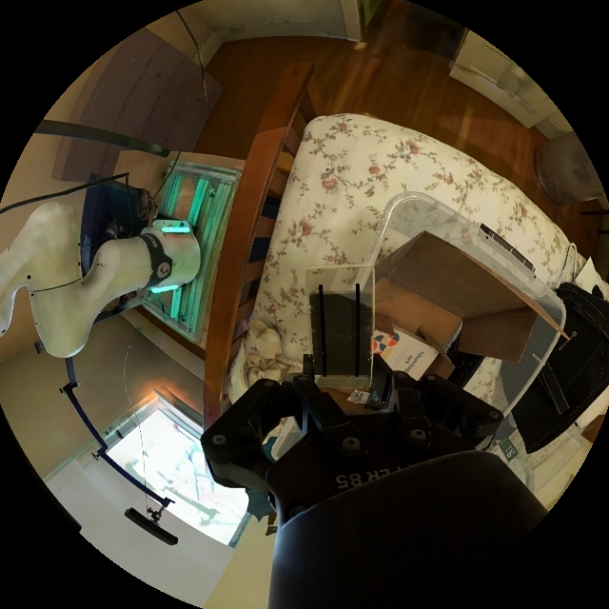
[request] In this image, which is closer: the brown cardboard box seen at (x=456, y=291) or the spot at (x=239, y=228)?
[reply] brown cardboard box seen at (x=456, y=291)
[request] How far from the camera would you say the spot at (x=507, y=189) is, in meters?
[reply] 0.339
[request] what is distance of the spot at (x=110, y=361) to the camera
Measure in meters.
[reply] 1.218
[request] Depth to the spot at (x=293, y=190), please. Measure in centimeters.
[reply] 48.4
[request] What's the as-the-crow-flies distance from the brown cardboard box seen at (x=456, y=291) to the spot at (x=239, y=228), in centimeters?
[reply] 44.1
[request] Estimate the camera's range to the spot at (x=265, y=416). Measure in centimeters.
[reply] 10.8
